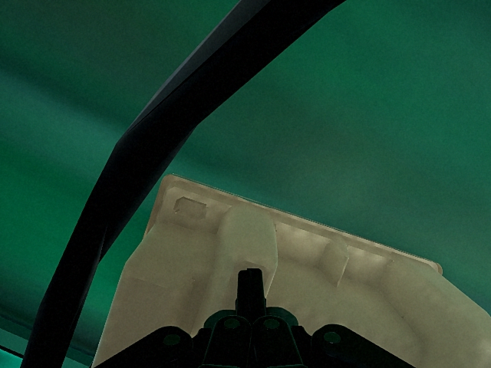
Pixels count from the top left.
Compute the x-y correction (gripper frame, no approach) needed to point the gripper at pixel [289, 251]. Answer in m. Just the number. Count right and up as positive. (0.029, -0.024)
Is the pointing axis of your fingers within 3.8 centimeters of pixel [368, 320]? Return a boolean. False
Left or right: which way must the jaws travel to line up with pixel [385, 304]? right
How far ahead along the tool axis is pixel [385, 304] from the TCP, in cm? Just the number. 6.0
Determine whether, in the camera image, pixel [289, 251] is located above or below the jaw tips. Above
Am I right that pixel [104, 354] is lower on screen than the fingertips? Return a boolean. True
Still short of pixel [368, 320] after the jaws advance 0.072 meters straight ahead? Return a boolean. False
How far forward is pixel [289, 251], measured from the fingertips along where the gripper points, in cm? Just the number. 8.7
